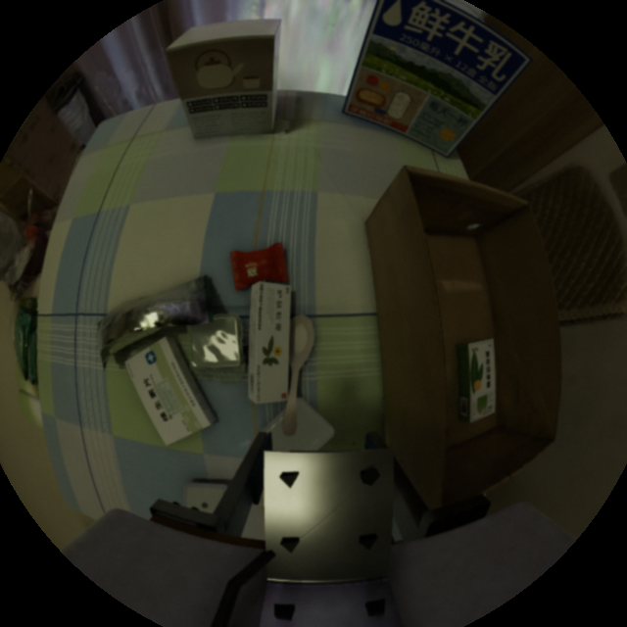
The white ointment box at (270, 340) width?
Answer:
~4.3 cm.
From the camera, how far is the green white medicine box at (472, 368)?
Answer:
~26.4 cm.
